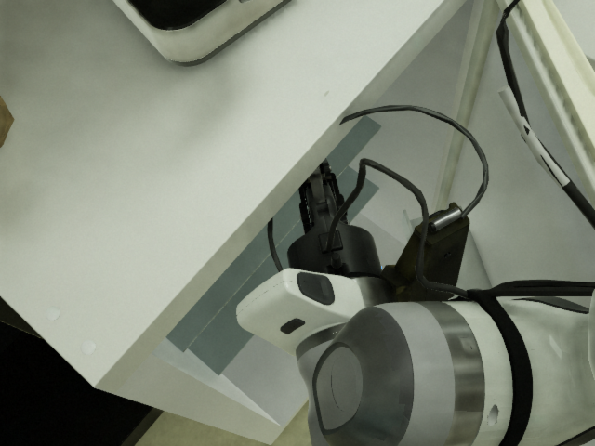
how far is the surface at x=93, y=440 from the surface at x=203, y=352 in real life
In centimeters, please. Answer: 32.6 centimetres
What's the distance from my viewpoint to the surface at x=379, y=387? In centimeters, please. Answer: 37.6 centimetres
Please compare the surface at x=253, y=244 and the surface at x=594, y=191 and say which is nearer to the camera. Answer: the surface at x=594, y=191
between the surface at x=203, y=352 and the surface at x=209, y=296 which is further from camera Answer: the surface at x=203, y=352
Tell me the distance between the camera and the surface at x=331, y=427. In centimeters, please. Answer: 41.7 centimetres
